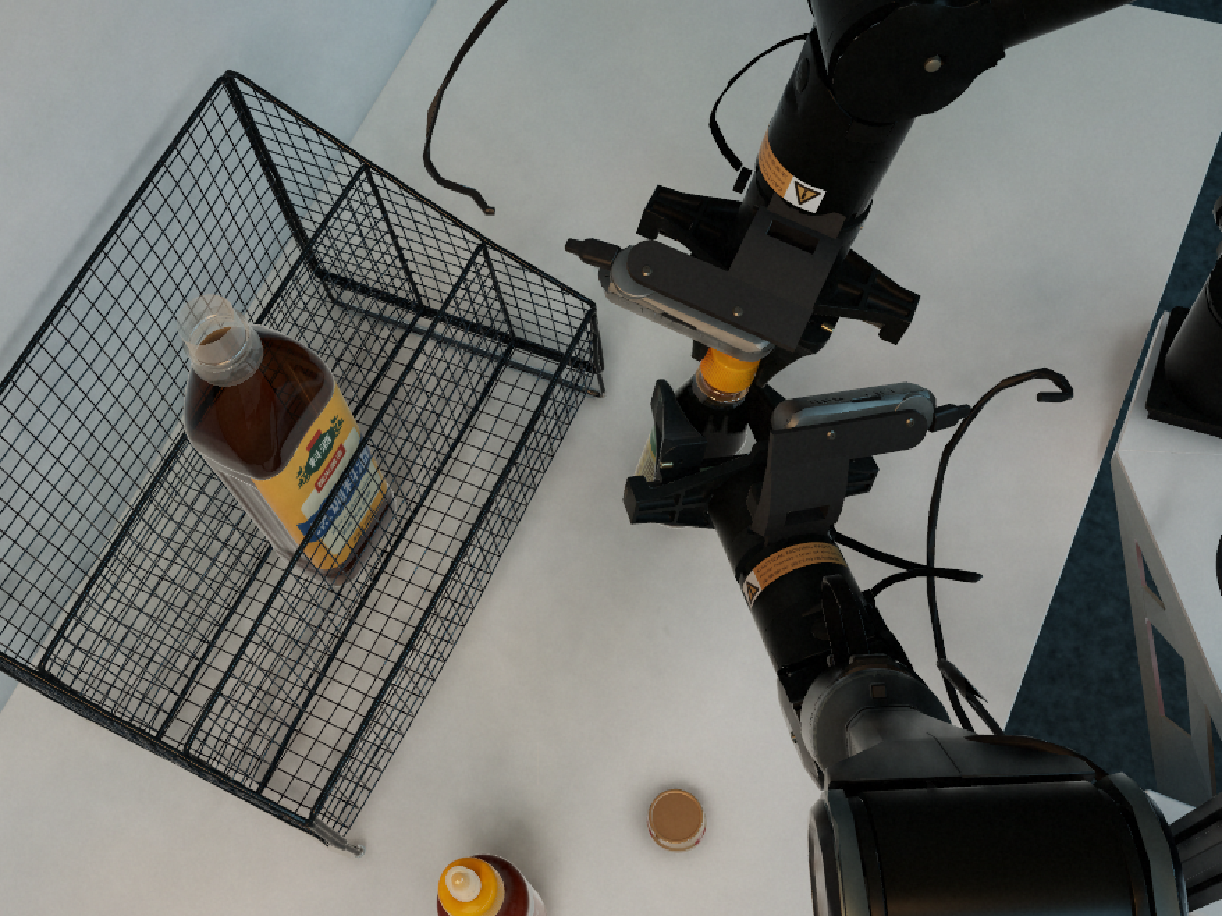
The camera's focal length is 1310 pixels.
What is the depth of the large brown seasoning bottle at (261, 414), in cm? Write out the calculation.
Physical size ≈ 8.3 cm
Edges: (204, 459), (325, 364)
Apparent size = √((325 - 204)² + (459 - 364)²) = 154 px
Depth = focal length × physical size / apparent size = 1310 × 8.3 / 154 = 70.6 cm
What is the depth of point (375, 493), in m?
0.779
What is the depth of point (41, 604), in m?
0.883
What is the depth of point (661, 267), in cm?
59.4
